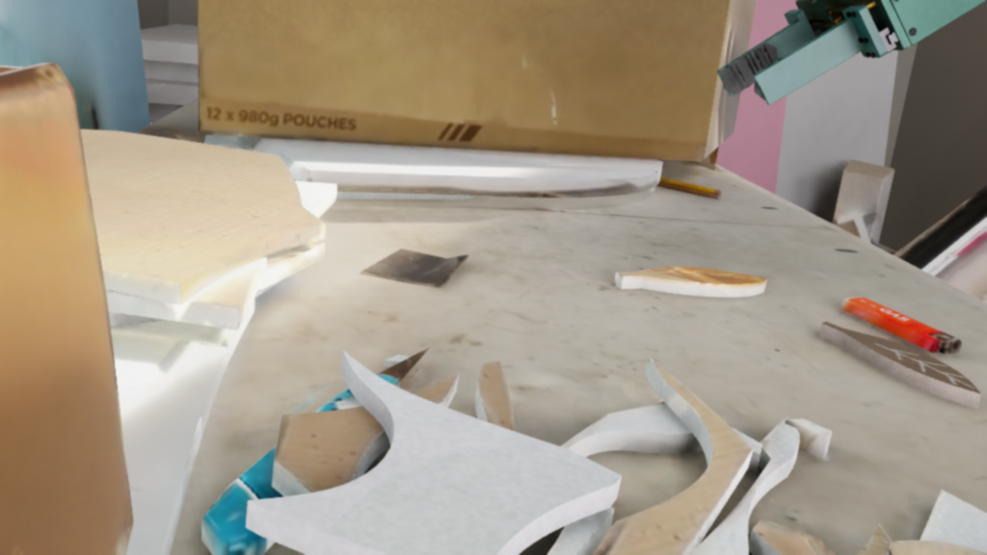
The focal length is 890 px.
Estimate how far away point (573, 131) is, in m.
1.005
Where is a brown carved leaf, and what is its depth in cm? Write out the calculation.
Pixel: (915, 360)
Endpoints: (821, 326), (980, 397)
Apparent span = √((980 − 821)² + (397 − 326)²) = 174 px
Physical span ≈ 11.1 cm
Depth = focal length × physical span ÷ apparent span = 890 × 11.1 ÷ 174 = 56.8 cm
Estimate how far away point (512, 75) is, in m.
0.969
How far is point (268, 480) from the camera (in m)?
0.327
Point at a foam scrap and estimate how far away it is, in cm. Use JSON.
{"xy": [773, 447], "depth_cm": 39.9}
